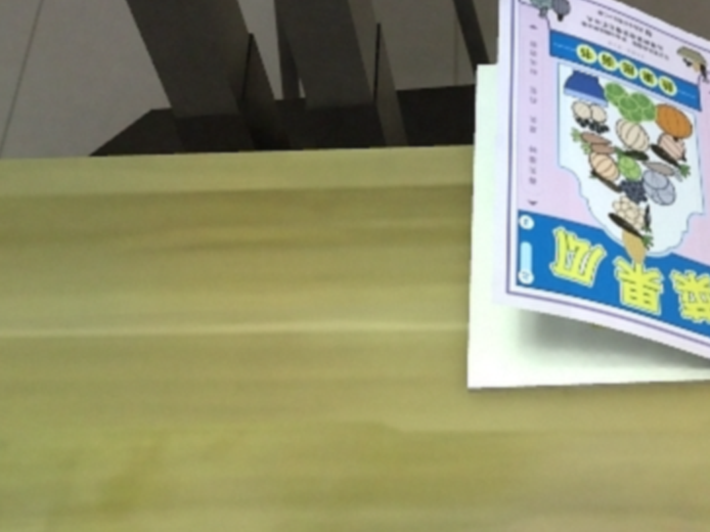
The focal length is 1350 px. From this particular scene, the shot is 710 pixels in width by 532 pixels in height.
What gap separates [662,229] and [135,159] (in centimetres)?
29.5

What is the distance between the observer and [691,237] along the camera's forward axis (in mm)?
622

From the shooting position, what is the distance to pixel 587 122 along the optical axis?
24.98 inches

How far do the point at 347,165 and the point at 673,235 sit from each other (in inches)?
7.38

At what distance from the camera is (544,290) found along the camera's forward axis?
57.3 centimetres

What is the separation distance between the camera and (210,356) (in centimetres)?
66.4

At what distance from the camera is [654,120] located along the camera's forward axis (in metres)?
0.655

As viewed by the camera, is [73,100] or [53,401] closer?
[53,401]

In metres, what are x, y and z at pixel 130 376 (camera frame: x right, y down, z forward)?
(-0.107, 0.053, 0.665)

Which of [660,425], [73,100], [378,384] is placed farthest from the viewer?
[73,100]

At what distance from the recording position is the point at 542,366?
0.621 meters

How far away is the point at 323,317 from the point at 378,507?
10.7 cm

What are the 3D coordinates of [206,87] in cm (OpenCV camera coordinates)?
(-10.0, -12.2, 93.0)

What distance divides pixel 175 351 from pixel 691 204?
25.9 cm

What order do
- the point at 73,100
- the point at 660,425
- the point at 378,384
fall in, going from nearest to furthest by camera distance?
1. the point at 660,425
2. the point at 378,384
3. the point at 73,100

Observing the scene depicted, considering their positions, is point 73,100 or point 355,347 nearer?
point 355,347

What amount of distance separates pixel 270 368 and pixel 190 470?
0.200 ft

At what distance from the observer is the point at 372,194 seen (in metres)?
0.705

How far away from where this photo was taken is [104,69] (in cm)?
187.8

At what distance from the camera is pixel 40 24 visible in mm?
1954

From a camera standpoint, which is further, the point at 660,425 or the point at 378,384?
the point at 378,384

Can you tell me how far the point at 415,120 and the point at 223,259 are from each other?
0.717 metres

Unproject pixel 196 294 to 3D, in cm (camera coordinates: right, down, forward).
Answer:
(-7.9, 1.4, 68.7)
